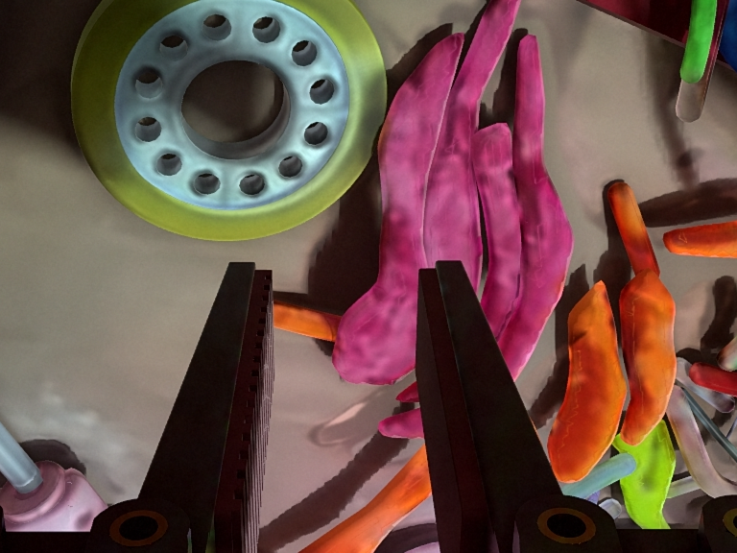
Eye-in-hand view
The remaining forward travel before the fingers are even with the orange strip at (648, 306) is 76 millimeters.
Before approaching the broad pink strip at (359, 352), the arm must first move 4 millimeters right and 39 millimeters down.
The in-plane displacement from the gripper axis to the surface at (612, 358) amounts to 73 millimeters right and 52 millimeters down.
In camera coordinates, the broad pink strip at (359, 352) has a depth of 258 millimeters.
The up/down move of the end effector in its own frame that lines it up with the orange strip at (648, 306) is 34 millimeters down.
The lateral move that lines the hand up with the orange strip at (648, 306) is 79 millimeters right.
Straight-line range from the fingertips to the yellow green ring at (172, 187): 65 millimeters.
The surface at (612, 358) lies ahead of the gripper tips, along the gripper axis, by 82 millimeters.
